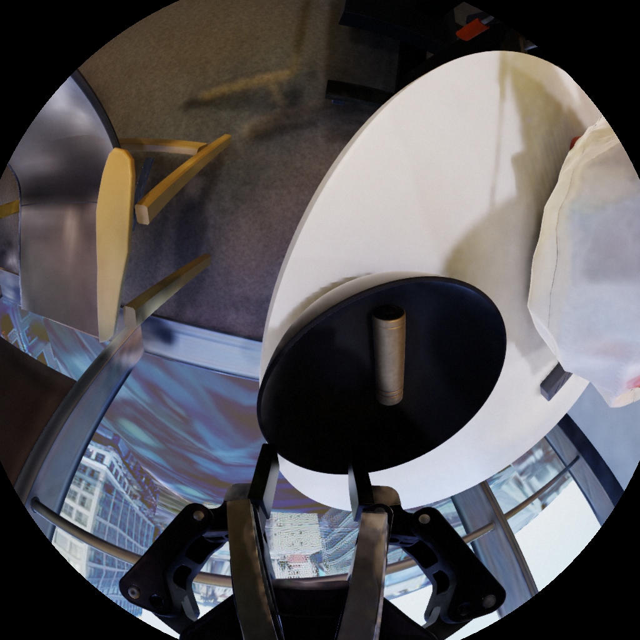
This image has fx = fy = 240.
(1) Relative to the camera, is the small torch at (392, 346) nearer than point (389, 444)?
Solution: Yes
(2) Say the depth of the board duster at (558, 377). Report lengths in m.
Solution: The image puts the board duster at (558, 377) at a depth of 0.264 m.
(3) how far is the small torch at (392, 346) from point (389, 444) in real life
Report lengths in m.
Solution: The Euclidean distance from point (389, 444) to the small torch at (392, 346) measures 0.101 m.
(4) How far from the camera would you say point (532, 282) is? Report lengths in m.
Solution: Along the camera's viewing axis, point (532, 282) is 0.166 m out.
